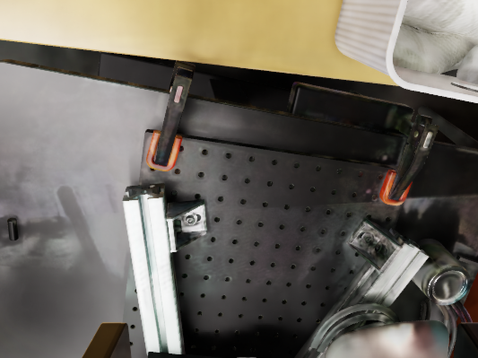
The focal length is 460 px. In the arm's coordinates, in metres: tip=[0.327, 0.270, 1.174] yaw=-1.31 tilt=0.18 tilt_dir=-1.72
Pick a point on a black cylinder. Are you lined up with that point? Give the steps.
Black cylinder: pixel (11, 230)
Where the gripper would land: (193, 42)
Offset right in the image ≈ -0.217 m
Offset up in the image ≈ -0.130 m
Image right, in the arm's axes = (cos(yaw), sin(yaw)) = (cos(-1.31), sin(-1.31)) = (0.258, -0.966)
Image up, in the arm's axes = (-sin(yaw), cos(yaw)) = (0.966, 0.258)
Move = offset right * image right + offset up * image up = -0.217 * (0.258, -0.966) + (-0.130) * (0.966, 0.258) = (-0.182, 0.176) m
Target = tip + move = (0.327, 0.270) + (-0.182, 0.176) = (0.145, 0.446) m
Length of the move = sqrt((-0.182)^2 + 0.176^2) = 0.253 m
Lined up (within 0.02 m)? 0.253 >= 0.02, so no
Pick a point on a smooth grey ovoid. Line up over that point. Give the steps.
Smooth grey ovoid: pixel (396, 339)
Where the gripper would land: (193, 42)
Offset right in the image ≈ 0.191 m
Offset up in the image ≈ -0.261 m
Image right, in the arm's axes = (cos(yaw), sin(yaw)) = (cos(-1.31), sin(-1.31)) = (0.258, -0.966)
Image up, in the arm's axes = (-sin(yaw), cos(yaw)) = (0.966, 0.258)
Move = offset right * image right + offset up * image up = 0.191 * (0.258, -0.966) + (-0.261) * (0.966, 0.258) = (-0.203, -0.252) m
Target = tip + move = (0.327, 0.270) + (-0.203, -0.252) = (0.124, 0.018) m
Length of the move = sqrt((-0.203)^2 + (-0.252)^2) = 0.324 m
Lined up before the move (within 0.02 m)? 0.324 >= 0.02, so no
